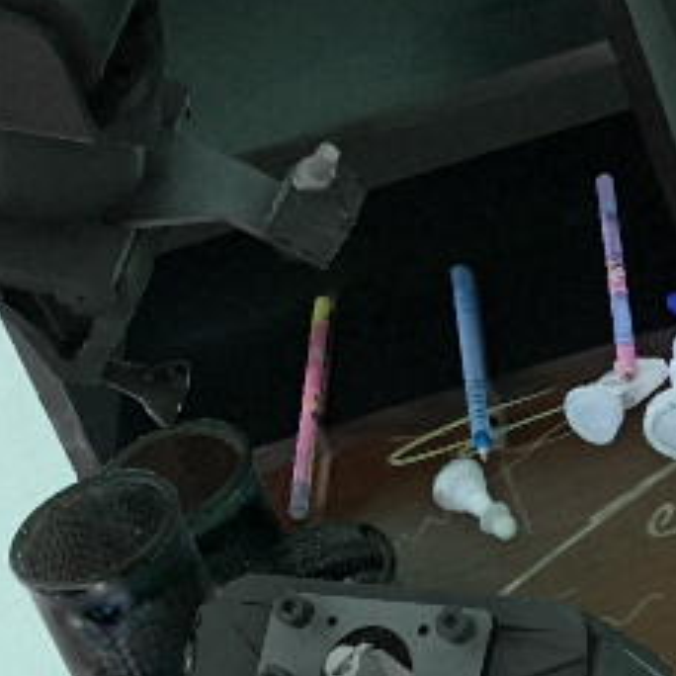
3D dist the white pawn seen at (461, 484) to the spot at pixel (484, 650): 0.65 m
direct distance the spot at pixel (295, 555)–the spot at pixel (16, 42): 0.27 m
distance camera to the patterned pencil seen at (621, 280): 1.37 m
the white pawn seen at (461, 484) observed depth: 1.30 m
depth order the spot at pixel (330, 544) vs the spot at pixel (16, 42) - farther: the spot at pixel (330, 544)
